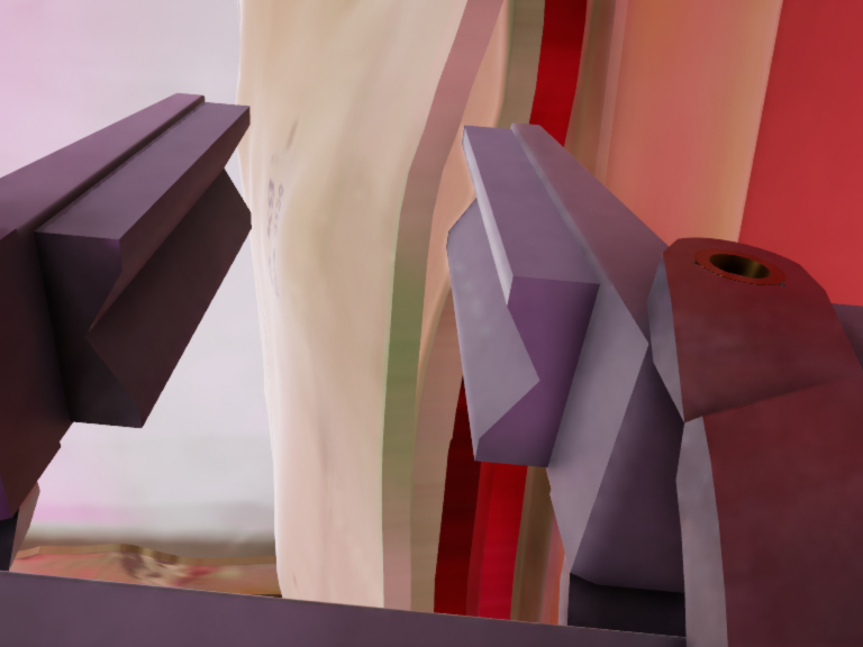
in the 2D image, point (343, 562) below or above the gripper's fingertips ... Below
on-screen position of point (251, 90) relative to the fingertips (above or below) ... Above
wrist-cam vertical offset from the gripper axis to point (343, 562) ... Down 4.0 in
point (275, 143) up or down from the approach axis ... Down
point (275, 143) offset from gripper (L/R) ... Left 1.2 in
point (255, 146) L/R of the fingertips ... Left
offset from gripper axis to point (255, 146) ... Left 1.8 in, then down 1.1 in
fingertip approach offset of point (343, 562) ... 0.2 in
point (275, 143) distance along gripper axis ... 3.8 in
